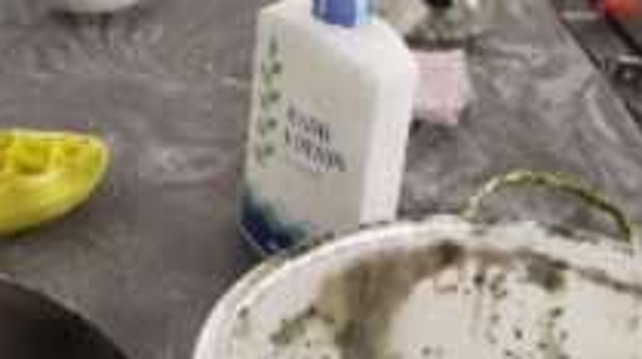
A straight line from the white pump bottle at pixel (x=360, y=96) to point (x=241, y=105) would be 269 millimetres long.
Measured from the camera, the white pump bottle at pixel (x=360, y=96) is 662 millimetres away.
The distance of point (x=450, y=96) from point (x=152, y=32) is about 243 millimetres.
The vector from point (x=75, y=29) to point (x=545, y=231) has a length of 519 millimetres.
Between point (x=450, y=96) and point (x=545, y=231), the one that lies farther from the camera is point (x=450, y=96).
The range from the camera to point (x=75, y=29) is 1003 millimetres.
